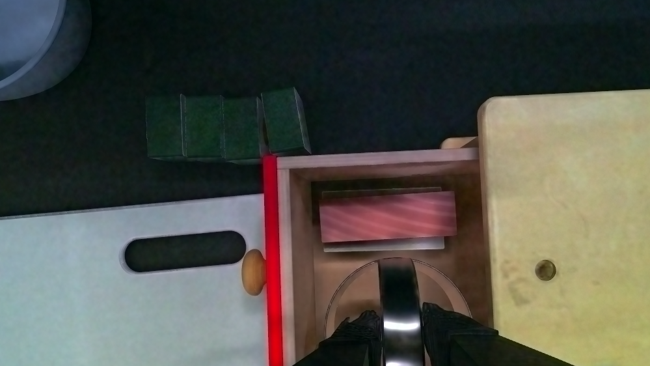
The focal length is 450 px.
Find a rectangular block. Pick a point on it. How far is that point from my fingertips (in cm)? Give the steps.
Where the fingertips would meet: at (399, 316), depth: about 13.9 cm
Rectangular block: at (404, 209), depth: about 25.1 cm
Forward = object depth - fingertip depth = 25.1 - 13.9 = 11.2 cm
Right of the fingertips: about 1.4 cm
Down from the fingertips: about -2.8 cm
Straight-line distance = sqrt(forward^2 + right^2 + down^2) = sqrt(11.2^2 + 1.4^2 + (-2.8)^2) = 11.6 cm
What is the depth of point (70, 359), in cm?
29.2
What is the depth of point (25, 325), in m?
0.293
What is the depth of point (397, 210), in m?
0.251
